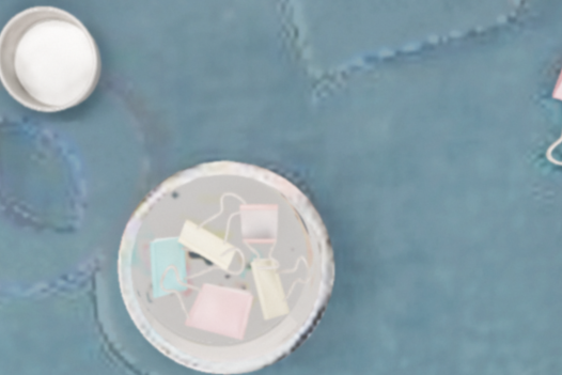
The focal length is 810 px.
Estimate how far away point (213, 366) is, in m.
0.40
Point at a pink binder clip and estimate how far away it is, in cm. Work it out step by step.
Pixel: (252, 217)
Endpoints: (242, 237), (276, 236)
Span in pixels = √((276 - 242)² + (237 - 236)²) = 34 px
Physical span ≈ 1.8 cm
Distance = focal length × physical span / span in pixels = 810 × 1.8 / 34 = 42.9 cm
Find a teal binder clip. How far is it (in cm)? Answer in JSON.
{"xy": [175, 255], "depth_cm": 43.5}
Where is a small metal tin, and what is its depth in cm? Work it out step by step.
Pixel: (36, 42)
Endpoints: (8, 21), (85, 98)
Span in pixels = √((85 - 8)² + (98 - 21)²) = 109 px
Physical span ≈ 5.2 cm
Distance = focal length × physical span / span in pixels = 810 × 5.2 / 109 = 38.6 cm
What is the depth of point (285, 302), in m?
0.44
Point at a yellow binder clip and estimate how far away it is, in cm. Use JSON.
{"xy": [206, 244], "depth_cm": 43.1}
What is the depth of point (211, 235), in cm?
43.5
